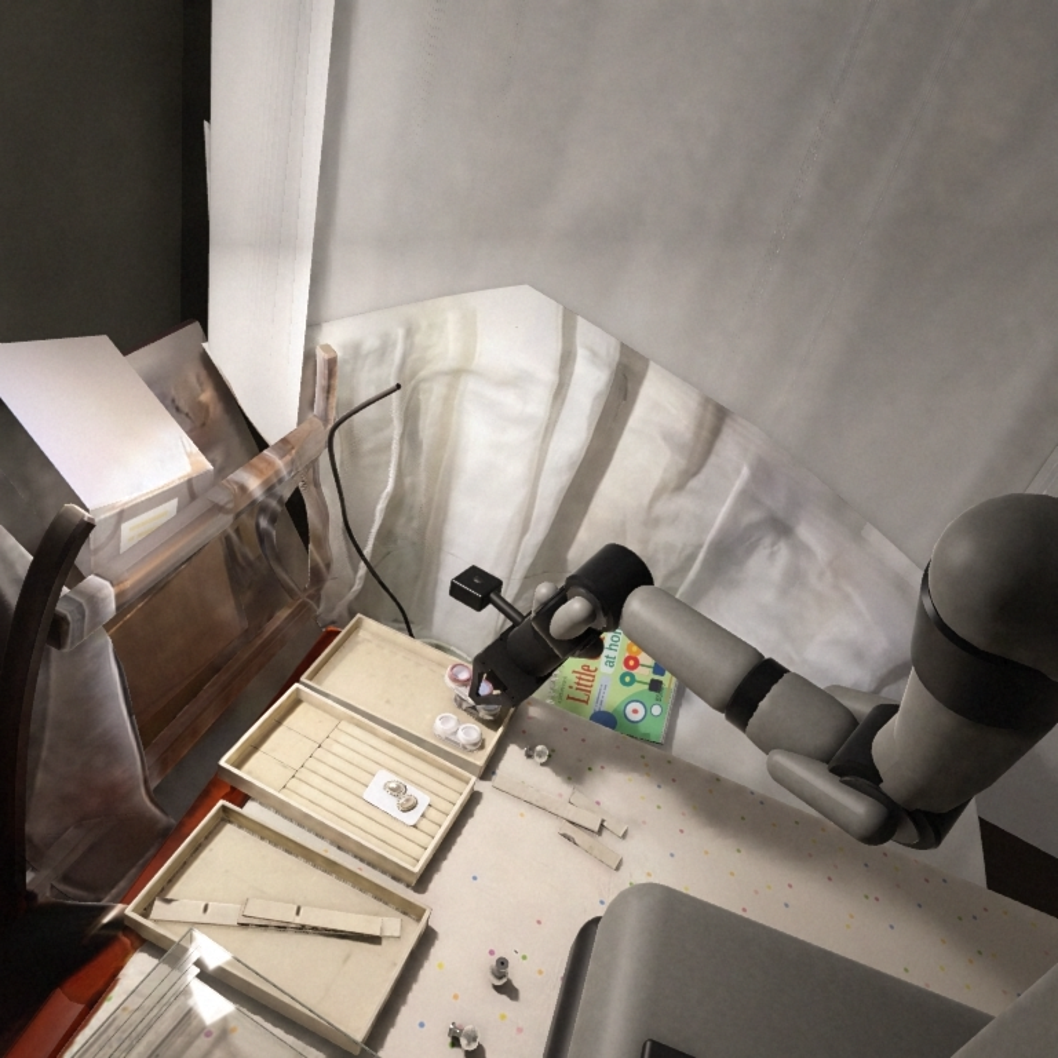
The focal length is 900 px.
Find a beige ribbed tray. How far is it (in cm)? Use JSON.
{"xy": [314, 784], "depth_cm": 89.3}
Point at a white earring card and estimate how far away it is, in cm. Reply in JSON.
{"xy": [396, 805], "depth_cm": 89.1}
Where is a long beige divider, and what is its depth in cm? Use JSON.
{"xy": [218, 916], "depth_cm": 77.3}
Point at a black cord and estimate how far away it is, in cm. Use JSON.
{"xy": [339, 486], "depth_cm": 90.1}
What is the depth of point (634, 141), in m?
0.93
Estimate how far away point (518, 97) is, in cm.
89.7
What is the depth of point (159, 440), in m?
0.81
